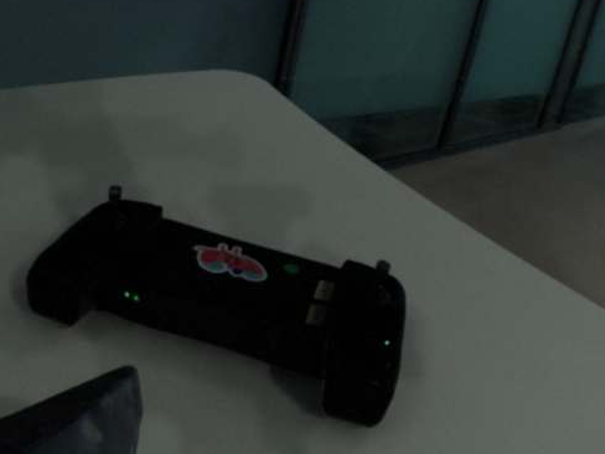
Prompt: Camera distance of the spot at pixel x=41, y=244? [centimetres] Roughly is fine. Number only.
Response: 40

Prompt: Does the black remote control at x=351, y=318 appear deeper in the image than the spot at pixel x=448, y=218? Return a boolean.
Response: false

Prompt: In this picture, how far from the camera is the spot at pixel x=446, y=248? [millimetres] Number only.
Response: 499

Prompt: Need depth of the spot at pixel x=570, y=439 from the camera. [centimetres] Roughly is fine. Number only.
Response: 33

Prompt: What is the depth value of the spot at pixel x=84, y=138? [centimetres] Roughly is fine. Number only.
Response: 55

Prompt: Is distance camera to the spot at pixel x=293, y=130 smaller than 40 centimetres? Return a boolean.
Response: false

